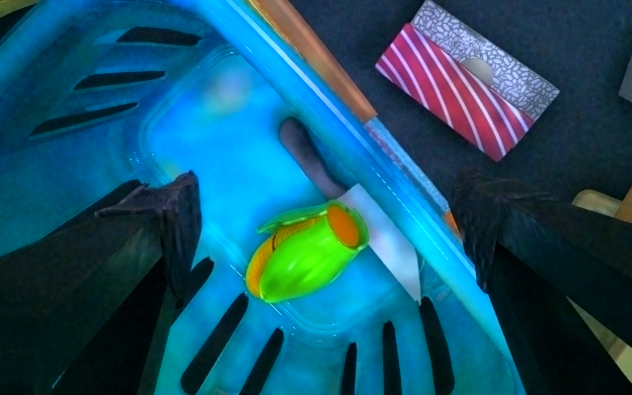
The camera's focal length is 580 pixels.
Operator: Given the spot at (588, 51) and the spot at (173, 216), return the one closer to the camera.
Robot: spot at (173, 216)
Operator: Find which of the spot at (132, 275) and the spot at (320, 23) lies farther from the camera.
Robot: spot at (320, 23)
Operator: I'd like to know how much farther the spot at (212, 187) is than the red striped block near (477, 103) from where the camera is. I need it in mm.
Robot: 71
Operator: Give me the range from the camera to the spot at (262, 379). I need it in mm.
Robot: 390
